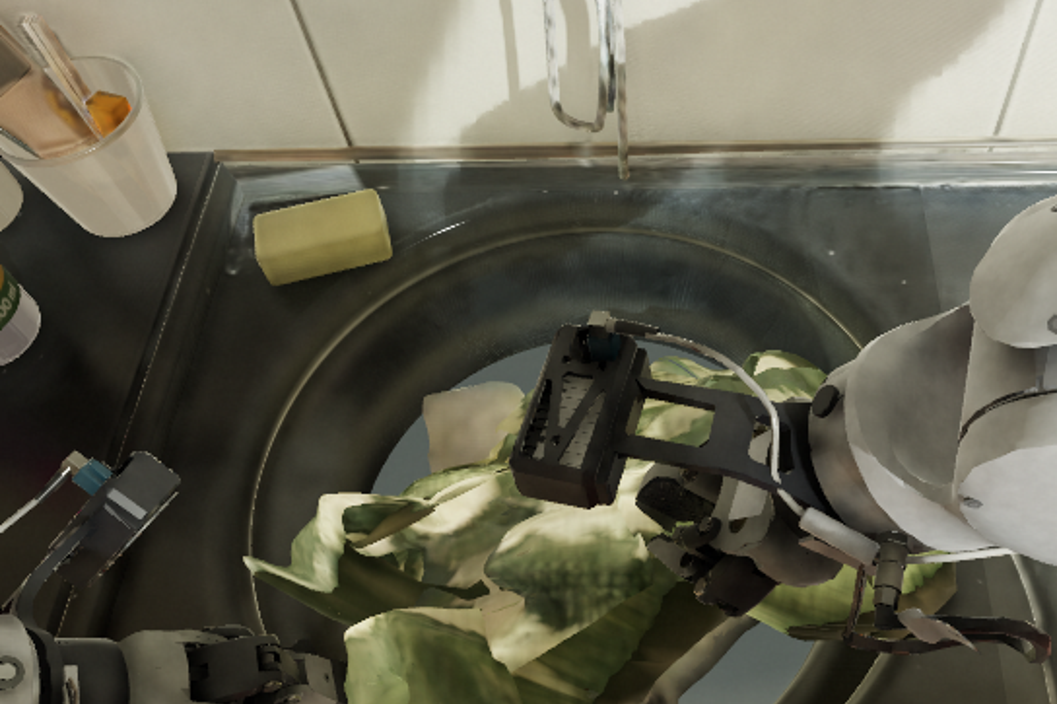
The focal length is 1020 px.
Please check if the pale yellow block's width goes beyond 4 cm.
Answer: Yes
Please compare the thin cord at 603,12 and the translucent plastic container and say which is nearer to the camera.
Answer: The thin cord
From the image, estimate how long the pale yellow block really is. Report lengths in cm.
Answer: Approximately 9.2 cm
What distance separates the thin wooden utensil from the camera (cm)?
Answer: Approximately 64.9 cm
